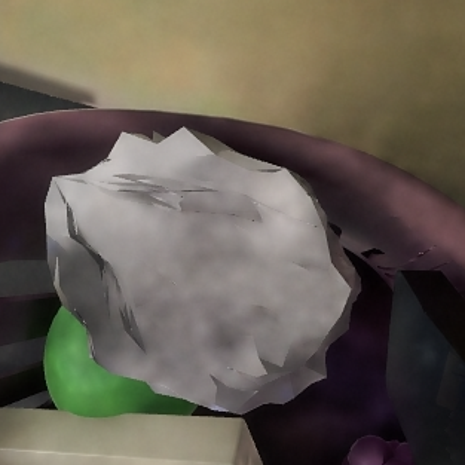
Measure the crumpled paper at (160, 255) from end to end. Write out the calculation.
Real span: about 5.3 cm
Edges: (44, 205), (342, 333)
Span in the image = sqrt((342 - 44)^2 + (333 - 205)^2) = 324 px
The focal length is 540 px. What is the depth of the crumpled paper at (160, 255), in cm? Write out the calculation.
Depth = focal length * real span / span in the image = 540 * 5.3 / 324 = 8.8 cm
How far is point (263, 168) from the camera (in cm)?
7.2
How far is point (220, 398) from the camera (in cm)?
9.1
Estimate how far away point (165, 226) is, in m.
0.08
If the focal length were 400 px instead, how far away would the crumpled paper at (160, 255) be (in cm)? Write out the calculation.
Depth = focal length * real span / span in the image = 400 * 5.3 / 324 = 6.5 cm
